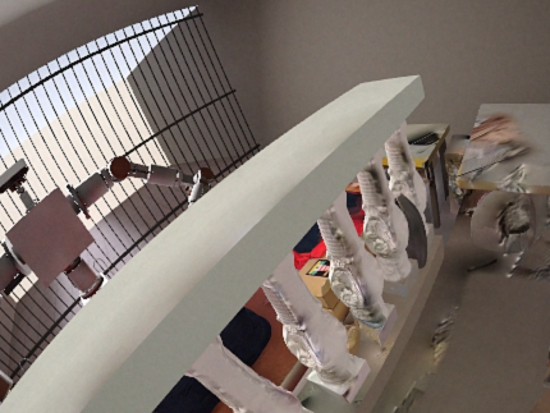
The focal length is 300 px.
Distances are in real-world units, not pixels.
The distance of the spot at x=316, y=241 from the spot at x=22, y=249 is about 113 cm.
The camera sees the spot at x=408, y=229 at a depth of 89 cm.
The spot at x=316, y=241 has a depth from the camera of 108 cm.
The photo places the spot at x=338, y=313 at a depth of 82 cm.
The spot at x=115, y=174 has a depth from the camera of 108 cm.
